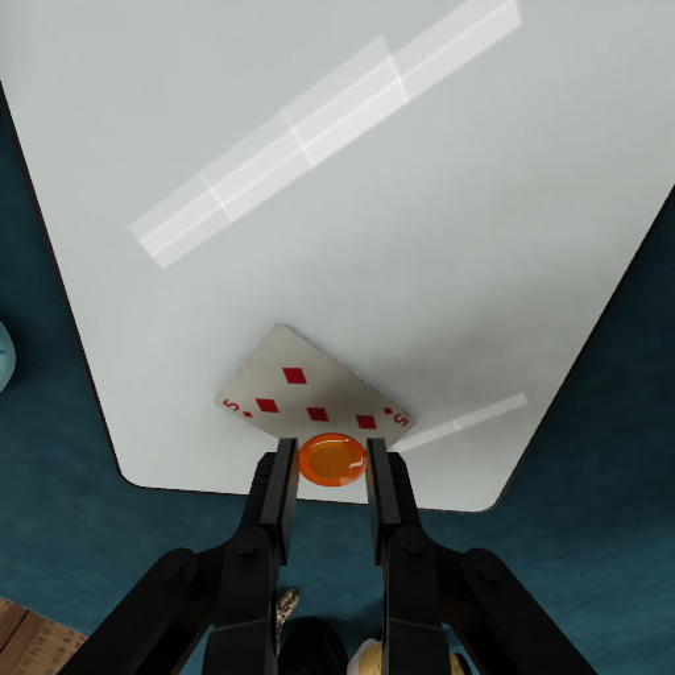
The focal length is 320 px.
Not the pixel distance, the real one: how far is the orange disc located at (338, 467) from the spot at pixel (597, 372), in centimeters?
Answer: 13.4 centimetres
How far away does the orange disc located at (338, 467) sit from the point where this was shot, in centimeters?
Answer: 12.6 centimetres
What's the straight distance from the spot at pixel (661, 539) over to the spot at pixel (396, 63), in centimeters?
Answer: 32.9 centimetres
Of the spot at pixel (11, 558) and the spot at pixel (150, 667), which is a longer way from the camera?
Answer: the spot at pixel (11, 558)
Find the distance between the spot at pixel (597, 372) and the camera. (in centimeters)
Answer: 15.5 centimetres
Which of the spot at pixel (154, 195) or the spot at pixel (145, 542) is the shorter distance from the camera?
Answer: the spot at pixel (154, 195)
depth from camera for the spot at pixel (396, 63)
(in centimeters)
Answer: 9.6 centimetres
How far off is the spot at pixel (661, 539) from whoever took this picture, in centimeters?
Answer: 22.2 centimetres
